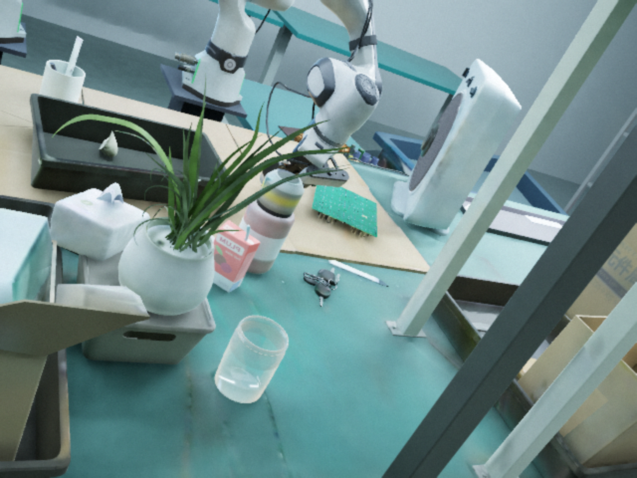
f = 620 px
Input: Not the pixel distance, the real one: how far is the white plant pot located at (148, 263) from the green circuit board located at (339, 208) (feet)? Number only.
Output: 2.7
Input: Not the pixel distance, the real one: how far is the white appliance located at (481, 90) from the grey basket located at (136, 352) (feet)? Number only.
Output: 3.6
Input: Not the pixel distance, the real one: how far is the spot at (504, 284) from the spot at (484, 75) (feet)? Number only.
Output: 1.8
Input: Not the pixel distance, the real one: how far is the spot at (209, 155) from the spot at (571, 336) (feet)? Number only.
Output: 2.7
